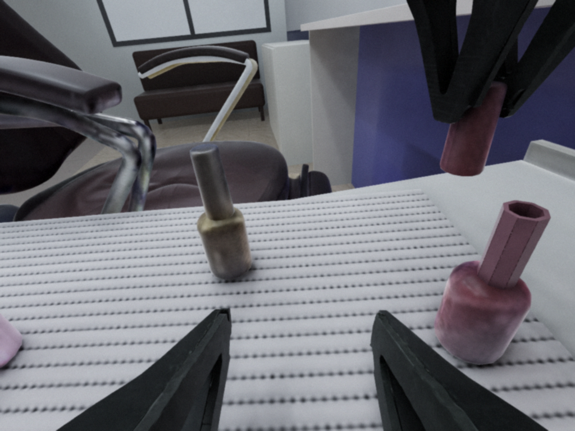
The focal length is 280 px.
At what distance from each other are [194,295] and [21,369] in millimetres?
81

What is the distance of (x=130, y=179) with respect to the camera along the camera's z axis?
25.6 centimetres

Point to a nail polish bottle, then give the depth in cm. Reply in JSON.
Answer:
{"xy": [229, 242], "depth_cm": 15.2}

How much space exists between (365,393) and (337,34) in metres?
1.600

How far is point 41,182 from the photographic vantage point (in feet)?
1.711

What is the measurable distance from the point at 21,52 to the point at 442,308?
0.789 m

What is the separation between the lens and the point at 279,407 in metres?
0.108

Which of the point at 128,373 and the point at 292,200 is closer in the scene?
the point at 128,373

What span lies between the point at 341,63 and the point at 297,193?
1143 mm

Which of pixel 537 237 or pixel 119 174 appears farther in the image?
pixel 119 174

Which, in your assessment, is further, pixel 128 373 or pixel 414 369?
pixel 128 373

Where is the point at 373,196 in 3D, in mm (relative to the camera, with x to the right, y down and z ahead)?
(72, -16, 235)

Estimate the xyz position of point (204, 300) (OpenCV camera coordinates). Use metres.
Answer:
(-0.047, 0.048, 0.156)

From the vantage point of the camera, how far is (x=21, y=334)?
14.7 cm

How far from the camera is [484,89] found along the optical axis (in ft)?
0.296

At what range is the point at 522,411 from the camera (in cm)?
10.1

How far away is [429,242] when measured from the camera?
0.181m

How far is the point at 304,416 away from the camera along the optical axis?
0.105 metres
